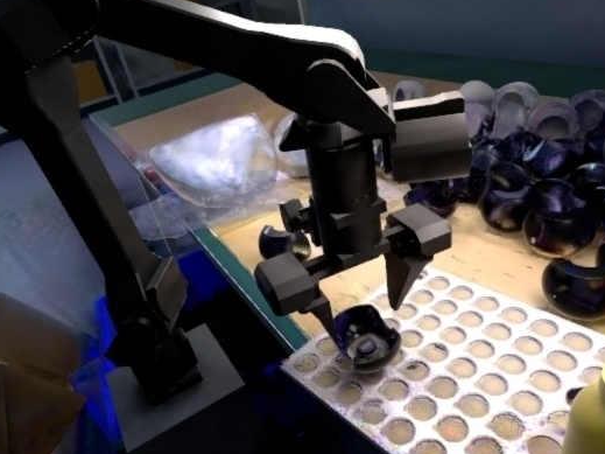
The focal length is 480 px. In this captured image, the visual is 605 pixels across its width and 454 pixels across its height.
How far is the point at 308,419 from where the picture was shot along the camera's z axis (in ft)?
3.632

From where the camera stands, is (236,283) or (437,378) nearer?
(437,378)

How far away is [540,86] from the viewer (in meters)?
1.185

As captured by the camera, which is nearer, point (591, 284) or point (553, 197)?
point (591, 284)

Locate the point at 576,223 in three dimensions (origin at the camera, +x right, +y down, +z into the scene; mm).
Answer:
(334, -4, 580)

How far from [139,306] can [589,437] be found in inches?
15.34

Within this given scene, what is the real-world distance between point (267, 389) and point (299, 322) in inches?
10.28

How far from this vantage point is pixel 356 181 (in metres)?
0.386

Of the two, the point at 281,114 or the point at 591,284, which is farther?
the point at 281,114

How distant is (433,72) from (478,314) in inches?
44.05

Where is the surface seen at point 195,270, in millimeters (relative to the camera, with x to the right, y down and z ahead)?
(-275, 111, 1217)

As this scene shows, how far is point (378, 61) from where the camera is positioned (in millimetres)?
1767

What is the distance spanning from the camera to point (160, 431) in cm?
50.6

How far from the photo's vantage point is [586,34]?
122.0cm

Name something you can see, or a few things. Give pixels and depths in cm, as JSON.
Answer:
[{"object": "black half shell", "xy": [569, 235], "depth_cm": 58.1}, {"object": "clear bag", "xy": [195, 211], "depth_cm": 90.6}, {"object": "large clear bags", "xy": [210, 160], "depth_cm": 93.8}]

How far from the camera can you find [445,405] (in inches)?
17.72

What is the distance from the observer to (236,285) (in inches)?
28.81

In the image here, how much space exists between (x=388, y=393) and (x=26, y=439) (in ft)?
2.506
